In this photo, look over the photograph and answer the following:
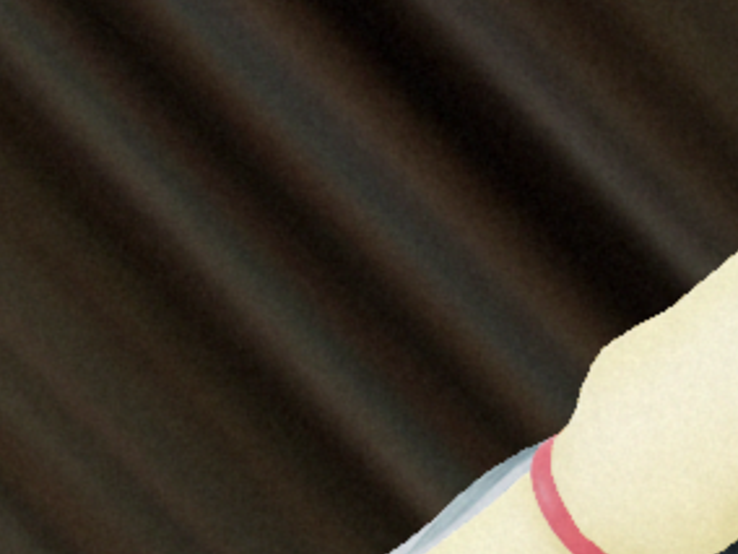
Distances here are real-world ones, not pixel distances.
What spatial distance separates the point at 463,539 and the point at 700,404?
0.05 metres

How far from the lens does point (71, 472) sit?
1017mm

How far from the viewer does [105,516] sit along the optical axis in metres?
1.02

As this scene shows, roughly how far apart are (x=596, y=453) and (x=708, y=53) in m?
0.33

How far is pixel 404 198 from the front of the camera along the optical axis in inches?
38.46

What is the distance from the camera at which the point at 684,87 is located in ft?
3.14

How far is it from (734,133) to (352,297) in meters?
0.09

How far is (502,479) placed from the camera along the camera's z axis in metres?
0.70

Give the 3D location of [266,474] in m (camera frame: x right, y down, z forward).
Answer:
(-0.023, 0.044, 1.013)

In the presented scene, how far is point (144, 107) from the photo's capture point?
3.190 ft

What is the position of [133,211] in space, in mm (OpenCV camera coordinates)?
(-51, -14, 985)

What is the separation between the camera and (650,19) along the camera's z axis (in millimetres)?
951

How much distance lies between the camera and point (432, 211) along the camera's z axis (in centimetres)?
97.7

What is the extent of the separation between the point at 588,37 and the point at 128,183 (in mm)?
106
